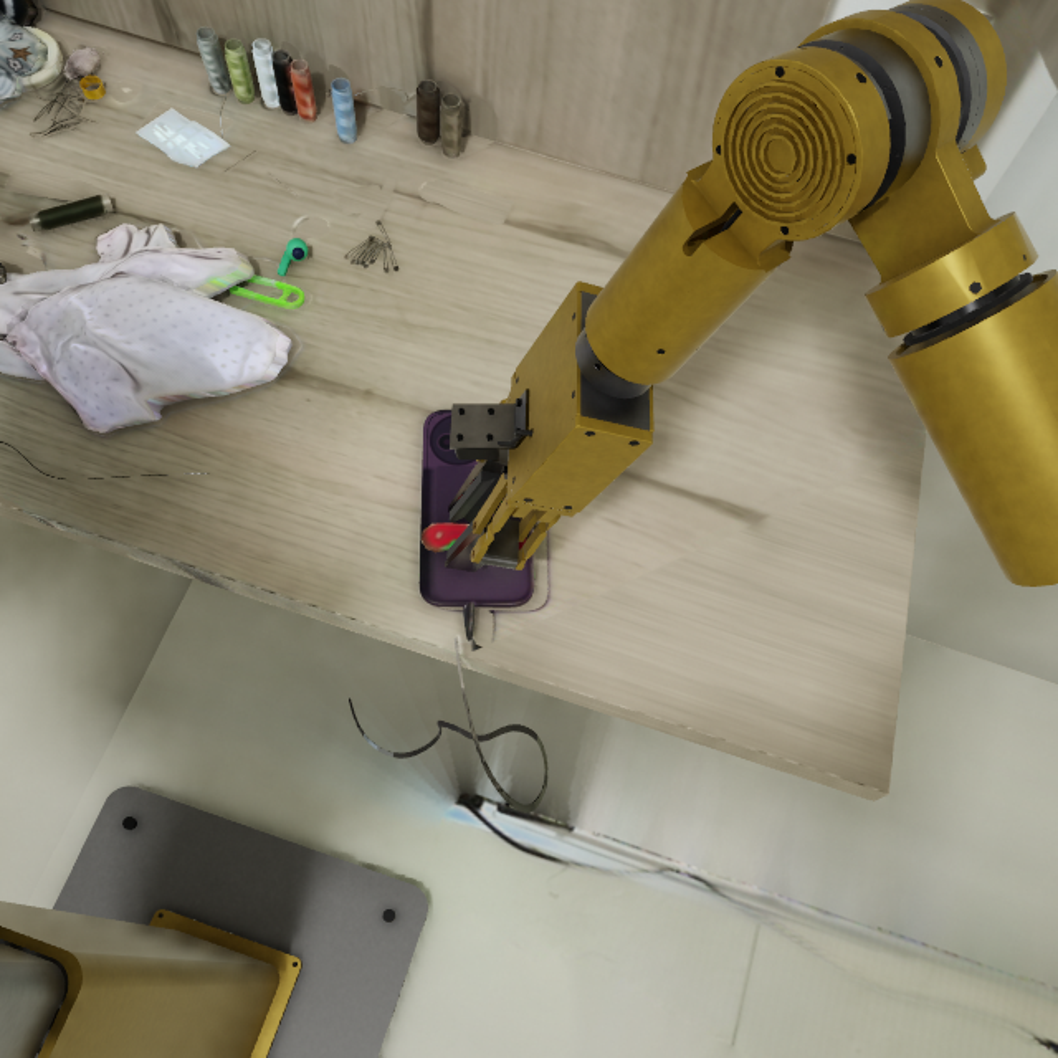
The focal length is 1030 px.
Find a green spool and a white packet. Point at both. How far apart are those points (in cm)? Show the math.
Green spool: at (240, 58), depth ≈ 83.2 cm
White packet: at (194, 151), depth ≈ 84.8 cm
Gap across the image ≈ 8.1 cm
Depth gap = 84.8 - 83.2 = 1.6 cm
Straight-line distance = sqrt(gap across the image^2 + depth gap^2) = sqrt(8.1^2 + 1.6^2) = 8.3 cm
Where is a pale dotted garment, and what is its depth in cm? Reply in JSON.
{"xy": [151, 308], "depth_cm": 73.5}
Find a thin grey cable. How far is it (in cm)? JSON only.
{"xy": [524, 807], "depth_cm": 68.3}
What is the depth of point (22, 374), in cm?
75.1
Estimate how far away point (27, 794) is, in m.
1.368
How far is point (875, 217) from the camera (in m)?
0.397
